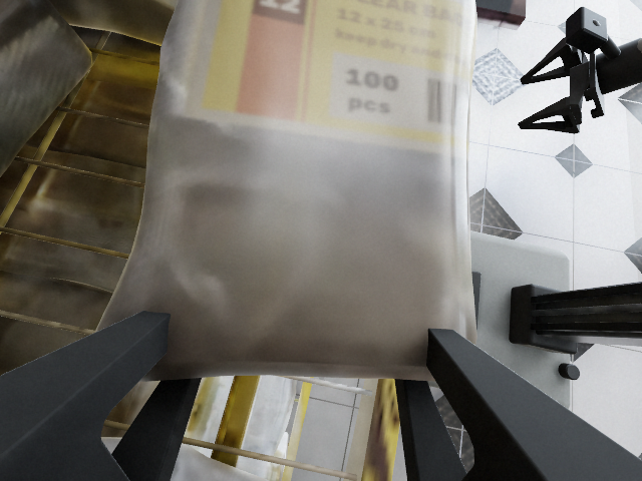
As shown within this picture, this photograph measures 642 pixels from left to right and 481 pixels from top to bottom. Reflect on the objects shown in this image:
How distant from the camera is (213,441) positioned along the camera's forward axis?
28.9 centimetres

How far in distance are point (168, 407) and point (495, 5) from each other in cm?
188.6

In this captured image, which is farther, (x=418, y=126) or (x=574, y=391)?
(x=574, y=391)

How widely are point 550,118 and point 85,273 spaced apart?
1.667 metres

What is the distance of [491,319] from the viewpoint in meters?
0.873

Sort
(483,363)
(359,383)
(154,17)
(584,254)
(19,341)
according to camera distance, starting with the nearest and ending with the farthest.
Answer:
1. (483,363)
2. (154,17)
3. (19,341)
4. (359,383)
5. (584,254)

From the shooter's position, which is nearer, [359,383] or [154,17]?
[154,17]

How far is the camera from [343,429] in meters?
0.964

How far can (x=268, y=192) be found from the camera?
8.6 centimetres

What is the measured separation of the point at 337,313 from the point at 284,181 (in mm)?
39

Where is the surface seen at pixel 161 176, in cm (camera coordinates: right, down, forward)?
(-4.5, -1.8, 8.8)

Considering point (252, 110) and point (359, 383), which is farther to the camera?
point (359, 383)

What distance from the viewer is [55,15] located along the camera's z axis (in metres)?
0.196

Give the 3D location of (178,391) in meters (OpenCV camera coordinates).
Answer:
(-0.042, 0.044, 0.091)

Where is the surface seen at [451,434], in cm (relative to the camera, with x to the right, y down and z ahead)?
(41.2, 61.1, 97.5)

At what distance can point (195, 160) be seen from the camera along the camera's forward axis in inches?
3.46

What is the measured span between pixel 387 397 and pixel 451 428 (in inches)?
39.94

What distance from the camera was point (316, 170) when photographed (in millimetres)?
88

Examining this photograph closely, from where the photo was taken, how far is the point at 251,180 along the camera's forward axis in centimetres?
8.6

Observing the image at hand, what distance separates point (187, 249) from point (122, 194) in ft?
0.805

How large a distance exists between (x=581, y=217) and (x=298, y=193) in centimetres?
150.7

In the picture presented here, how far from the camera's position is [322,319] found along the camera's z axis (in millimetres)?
79

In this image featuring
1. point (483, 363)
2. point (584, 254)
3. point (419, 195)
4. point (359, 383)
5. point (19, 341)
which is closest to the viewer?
point (483, 363)
